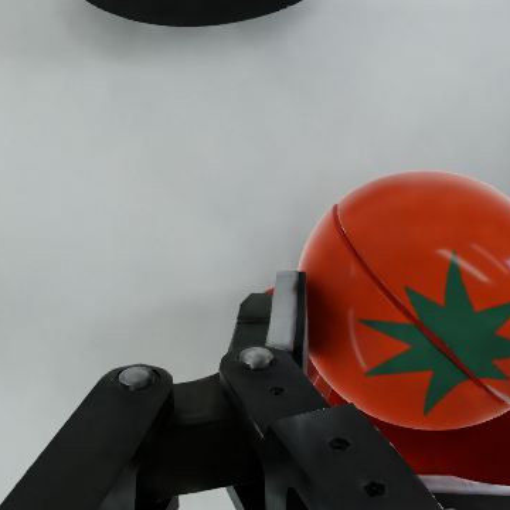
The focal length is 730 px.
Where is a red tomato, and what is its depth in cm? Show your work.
Location: (461, 329)
Endpoints: (419, 170), (450, 429)
Size in the image = sqrt((450 - 419)^2 + (429 - 170)^2) = 261 px
Actual size ≈ 5.6 cm
Depth = focal length * actual size / size in the image = 730 * 5.6 / 261 = 15.7 cm
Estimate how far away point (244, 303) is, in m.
0.15
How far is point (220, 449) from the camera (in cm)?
11.5
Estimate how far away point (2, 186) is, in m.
0.30
